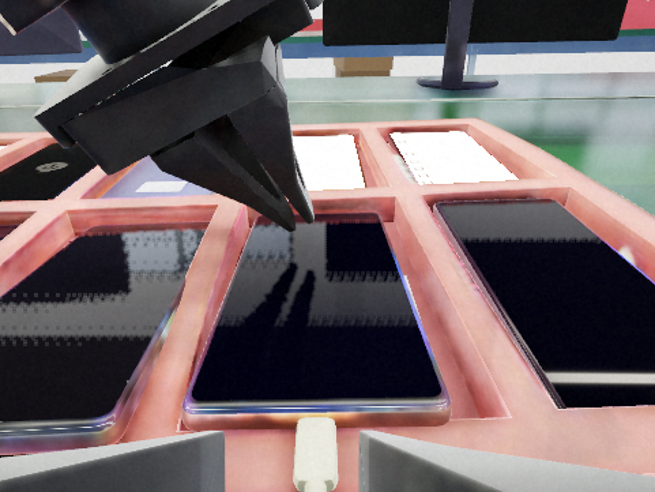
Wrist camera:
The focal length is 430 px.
Prompt: Relative to the cable plug near (322, 453), how far back does the surface at (128, 329) sit? I need it in cm.
Response: 4.7cm.

Prompt: Please tell me the depth of the surface at (469, 391) as seen from the camera. I need it in cm.
Response: 15.5cm.

Prompt: From the camera, how far is the surface at (452, 201)? I need it in cm.
Response: 27.4cm.

Prompt: How much larger is the depth of the surface at (480, 157) than that of the surface at (572, 442)? I need it in cm.
Response: 24.3cm.

Prompt: Of the surface at (533, 312) and the surface at (388, 425), which one is farther from the camera?
Response: The surface at (533, 312).

Prompt: Could you tell me how far apart the surface at (469, 391) and the cable plug near (322, 453) really are? I need it in cm.
Response: 7.1cm.

